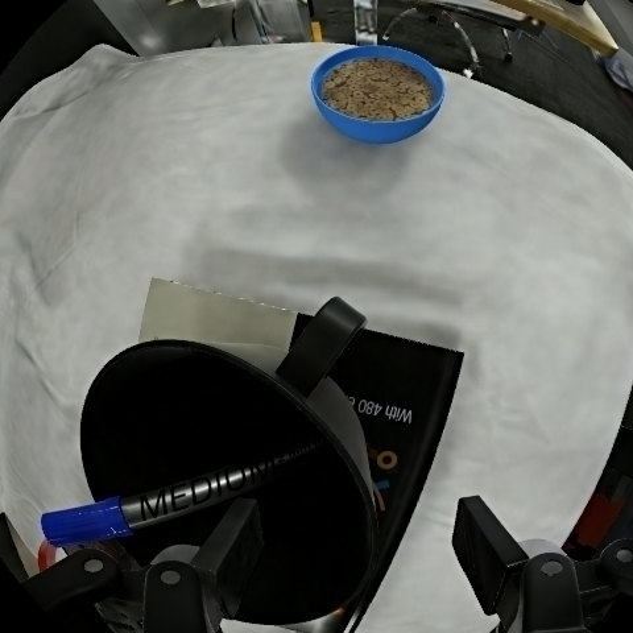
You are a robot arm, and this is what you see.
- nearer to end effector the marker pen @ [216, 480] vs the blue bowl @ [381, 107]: the marker pen
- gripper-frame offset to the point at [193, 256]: 12.4 cm to the left, 12.5 cm up, 11.1 cm forward
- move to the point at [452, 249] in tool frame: 6.9 cm to the right, 12.3 cm up, 9.8 cm forward
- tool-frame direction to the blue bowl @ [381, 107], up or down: up
